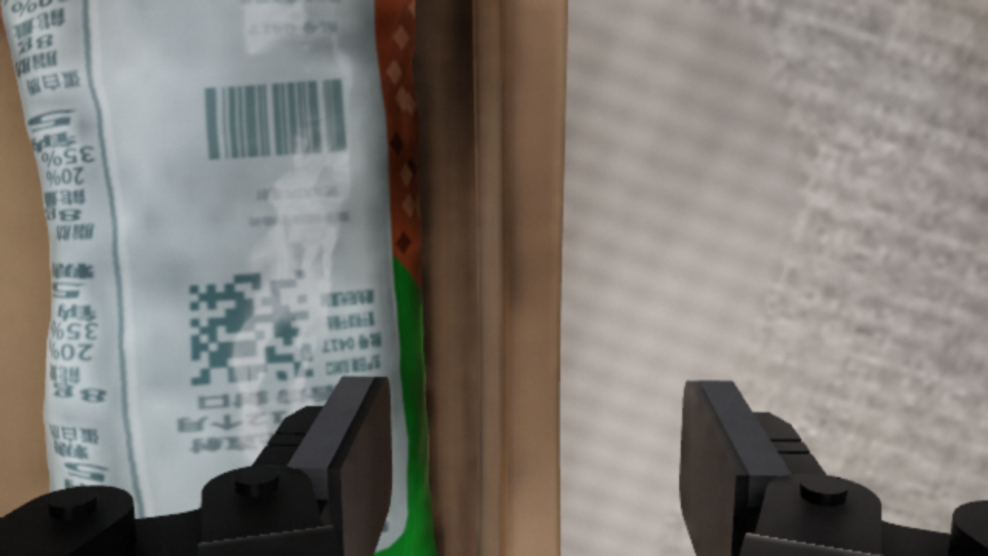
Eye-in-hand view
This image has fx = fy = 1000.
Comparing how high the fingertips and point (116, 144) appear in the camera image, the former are lower.
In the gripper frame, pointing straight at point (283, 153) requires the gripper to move up.
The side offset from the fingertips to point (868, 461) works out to 8.6 centimetres to the right.
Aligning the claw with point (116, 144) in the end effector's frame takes 9.0 centimetres to the left and 3.9 centimetres up.
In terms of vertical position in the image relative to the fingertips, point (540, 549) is further down.
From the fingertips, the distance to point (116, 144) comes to 12.1 centimetres.
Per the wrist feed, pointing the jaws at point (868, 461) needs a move down.
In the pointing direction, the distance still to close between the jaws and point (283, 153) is 6.9 centimetres.
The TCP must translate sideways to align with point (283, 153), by 5.4 centimetres to the left.
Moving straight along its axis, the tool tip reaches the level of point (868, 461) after 10.0 centimetres.
